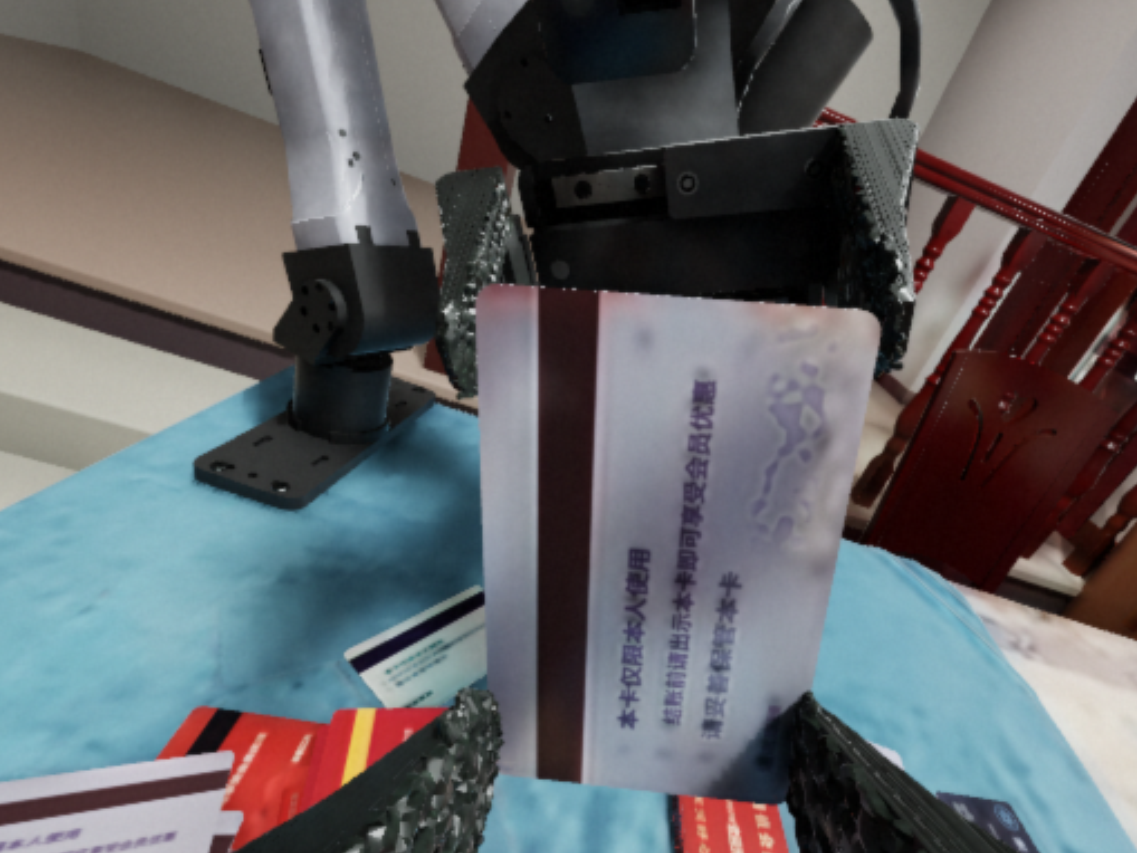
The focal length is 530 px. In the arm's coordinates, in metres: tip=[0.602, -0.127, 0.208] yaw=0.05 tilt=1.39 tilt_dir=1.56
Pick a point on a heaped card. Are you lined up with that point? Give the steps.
Heaped card: at (258, 775)
Where the gripper would land if lowered vertically: below the image
Gap right in the image ≈ -0.104 m
Gap up in the image ≈ 0.065 m
Image right, in the arm's axes = (cos(yaw), sin(yaw)) = (cos(0.05), sin(0.05)) = (0.999, 0.050)
Image up, in the arm's axes = (-sin(yaw), cos(yaw)) = (-0.050, 0.999)
Move = gap right · image right + gap up · image up = -0.104 · (0.999, 0.050) + 0.065 · (-0.050, 0.999) = (-0.107, 0.060) m
Target = tip + move = (0.602, -0.127) + (-0.107, 0.060) = (0.495, -0.067) m
Length of the move = √((-0.107)² + 0.060²) = 0.123 m
Lined up (within 0.02 m)? 0.123 ≥ 0.02, so no
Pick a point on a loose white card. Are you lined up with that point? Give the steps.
Loose white card: at (430, 644)
Where the gripper would land if lowered vertically: below the image
Gap right in the image ≈ -0.066 m
Gap up in the image ≈ 0.146 m
Image right, in the arm's axes = (cos(yaw), sin(yaw)) = (cos(0.05), sin(0.05)) = (0.999, 0.050)
Image up, in the arm's axes = (-sin(yaw), cos(yaw)) = (-0.050, 0.999)
Move = gap right · image right + gap up · image up = -0.066 · (0.999, 0.050) + 0.146 · (-0.050, 0.999) = (-0.073, 0.143) m
Target = tip + move = (0.602, -0.127) + (-0.073, 0.143) = (0.529, 0.016) m
Length of the move = √((-0.073)² + 0.143²) = 0.161 m
Lined up (within 0.02 m)? 0.161 ≥ 0.02, so no
